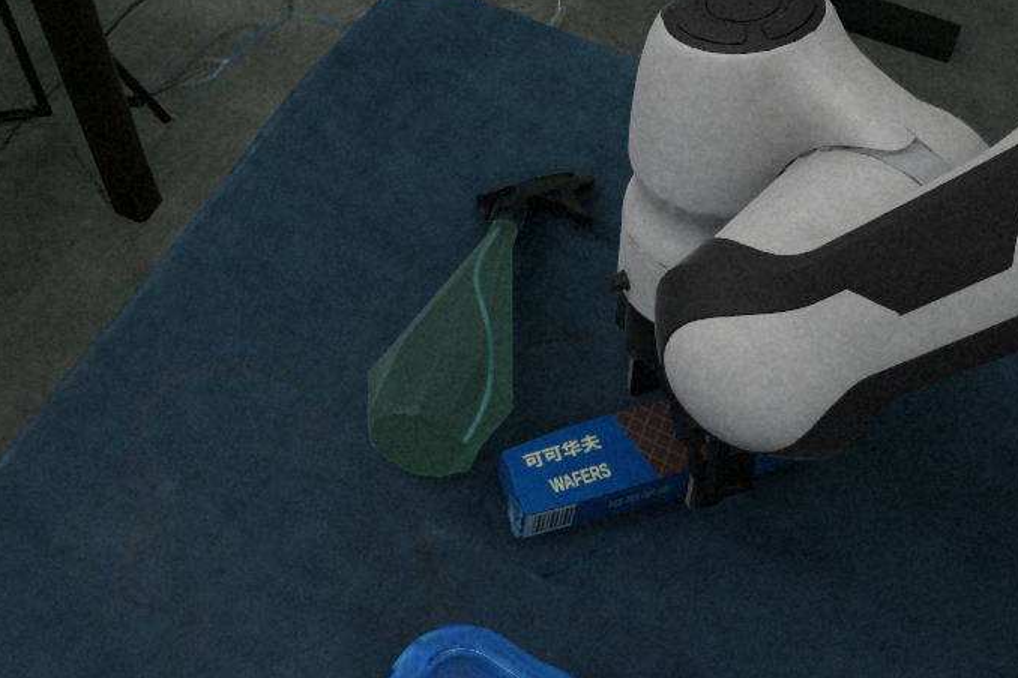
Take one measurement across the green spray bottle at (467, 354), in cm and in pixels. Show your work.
Real size ≈ 8.0 cm
Endpoints: (418, 314), (513, 393)
Size in the image = sqrt((513 - 418)^2 + (393 - 314)^2) = 124 px
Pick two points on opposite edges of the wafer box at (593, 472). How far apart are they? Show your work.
Real size ≈ 6.3 cm
Endpoints: (580, 423), (606, 517)
Size in the image = sqrt((606 - 580)^2 + (517 - 423)^2) = 98 px
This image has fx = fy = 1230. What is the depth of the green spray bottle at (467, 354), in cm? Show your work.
Depth = focal length * real size / size in the image = 1230 * 8.0 / 124 = 79.4 cm
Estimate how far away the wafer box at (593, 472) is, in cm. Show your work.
Depth = focal length * real size / size in the image = 1230 * 6.3 / 98 = 79.1 cm
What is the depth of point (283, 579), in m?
0.76
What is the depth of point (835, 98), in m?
0.51
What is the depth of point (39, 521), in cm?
77.8
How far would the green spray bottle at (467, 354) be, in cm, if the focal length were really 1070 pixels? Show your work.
Depth = focal length * real size / size in the image = 1070 * 8.0 / 124 = 69.0 cm
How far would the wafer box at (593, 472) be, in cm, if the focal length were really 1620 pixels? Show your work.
Depth = focal length * real size / size in the image = 1620 * 6.3 / 98 = 104.1 cm
